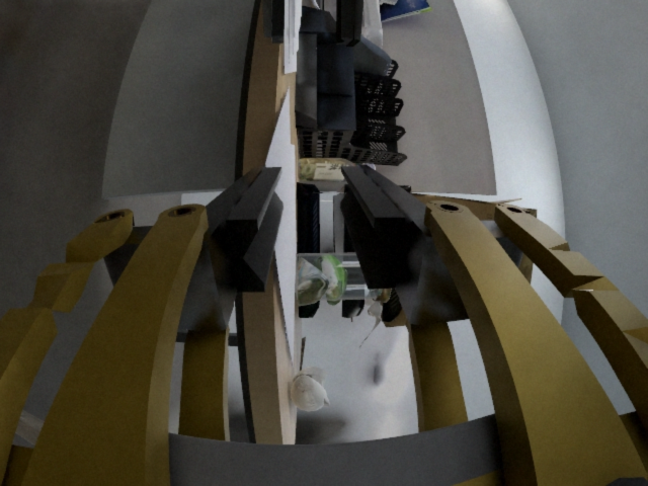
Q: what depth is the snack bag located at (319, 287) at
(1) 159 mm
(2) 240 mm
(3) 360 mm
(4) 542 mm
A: (4) 542 mm
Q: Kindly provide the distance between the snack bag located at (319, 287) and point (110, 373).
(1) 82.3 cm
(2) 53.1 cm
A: (2) 53.1 cm
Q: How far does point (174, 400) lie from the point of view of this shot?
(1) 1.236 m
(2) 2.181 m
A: (1) 1.236 m
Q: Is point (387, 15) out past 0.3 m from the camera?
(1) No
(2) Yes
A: (2) Yes
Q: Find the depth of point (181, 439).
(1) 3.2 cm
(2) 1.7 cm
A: (2) 1.7 cm
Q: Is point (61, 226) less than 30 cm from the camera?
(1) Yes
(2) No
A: (2) No
